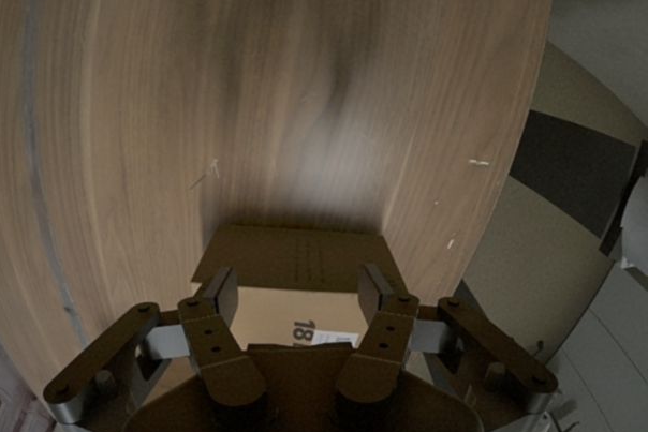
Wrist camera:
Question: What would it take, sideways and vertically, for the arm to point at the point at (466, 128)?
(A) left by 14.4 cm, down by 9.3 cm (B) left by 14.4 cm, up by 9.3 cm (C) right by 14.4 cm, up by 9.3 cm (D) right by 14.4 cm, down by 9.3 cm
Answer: C

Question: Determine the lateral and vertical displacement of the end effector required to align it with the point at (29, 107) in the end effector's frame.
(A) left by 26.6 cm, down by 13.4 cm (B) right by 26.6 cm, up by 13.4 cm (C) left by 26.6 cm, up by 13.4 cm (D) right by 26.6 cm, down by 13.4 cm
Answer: C

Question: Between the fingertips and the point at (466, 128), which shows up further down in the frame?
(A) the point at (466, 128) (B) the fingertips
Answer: B

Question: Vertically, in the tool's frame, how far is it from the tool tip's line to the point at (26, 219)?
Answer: Up by 1.5 cm

